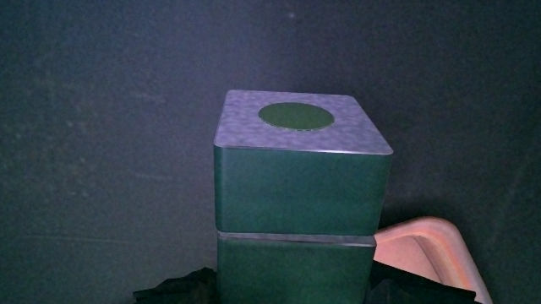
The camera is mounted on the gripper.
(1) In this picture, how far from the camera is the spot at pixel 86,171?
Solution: 0.183 meters
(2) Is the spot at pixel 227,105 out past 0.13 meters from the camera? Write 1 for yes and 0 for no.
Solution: 0
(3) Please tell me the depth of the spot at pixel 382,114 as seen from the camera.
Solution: 0.171 meters
